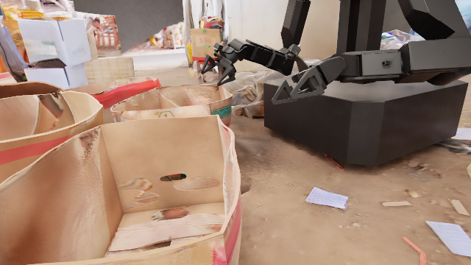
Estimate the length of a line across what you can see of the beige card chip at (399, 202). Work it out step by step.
Real size ≈ 7.3 cm
Opposite edges: (382, 204), (409, 202)
Size in pixels = √((409 - 382)² + (204 - 202)²) = 27 px
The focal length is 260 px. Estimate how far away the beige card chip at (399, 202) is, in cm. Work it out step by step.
Distance from the camera = focal length × real size / size in pixels = 260 × 7.3 / 27 = 70.3 cm
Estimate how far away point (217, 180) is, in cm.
70.7
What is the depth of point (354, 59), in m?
0.709
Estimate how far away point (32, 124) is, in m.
0.793
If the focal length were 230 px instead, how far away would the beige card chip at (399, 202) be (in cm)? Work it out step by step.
Distance from the camera = focal length × real size / size in pixels = 230 × 7.3 / 27 = 62.2 cm
